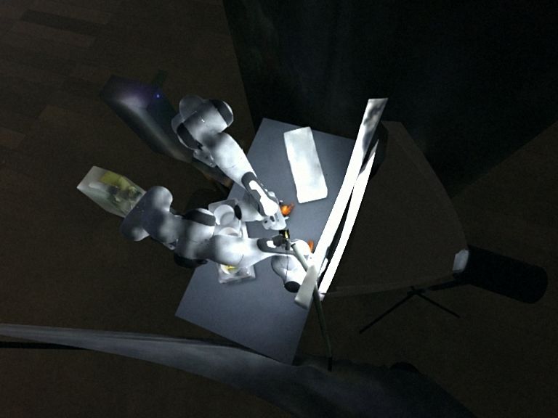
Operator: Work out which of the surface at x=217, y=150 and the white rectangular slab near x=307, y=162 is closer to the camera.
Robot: the surface at x=217, y=150
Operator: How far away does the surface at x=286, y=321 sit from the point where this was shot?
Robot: around 4.4ft
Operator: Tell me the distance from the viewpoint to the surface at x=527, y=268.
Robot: around 2.9ft
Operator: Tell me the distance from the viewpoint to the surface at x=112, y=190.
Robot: around 4.7ft
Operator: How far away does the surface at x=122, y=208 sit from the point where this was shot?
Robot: around 5.0ft
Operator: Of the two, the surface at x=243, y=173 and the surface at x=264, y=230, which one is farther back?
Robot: the surface at x=264, y=230
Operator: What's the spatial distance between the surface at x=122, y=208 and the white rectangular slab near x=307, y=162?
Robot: around 3.3ft
